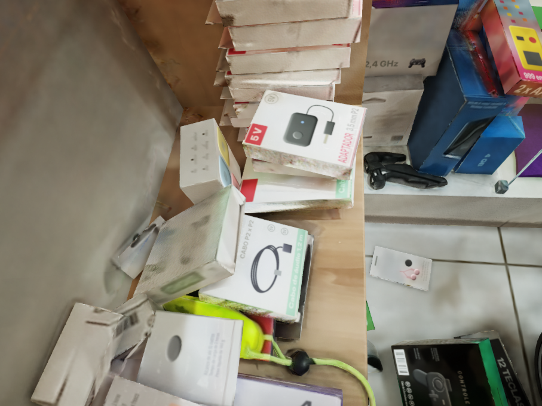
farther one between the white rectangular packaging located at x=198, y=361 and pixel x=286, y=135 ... pixel x=286, y=135
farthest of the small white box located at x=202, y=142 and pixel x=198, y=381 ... the small white box located at x=202, y=142
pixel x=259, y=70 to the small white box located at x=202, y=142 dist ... 8.3 cm
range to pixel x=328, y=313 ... 29.5 cm
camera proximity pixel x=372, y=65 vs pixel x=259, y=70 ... pixel x=259, y=70
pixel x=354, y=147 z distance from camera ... 26.8 cm
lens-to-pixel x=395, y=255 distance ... 71.6 cm
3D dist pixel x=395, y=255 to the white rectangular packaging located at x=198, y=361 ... 59.3 cm
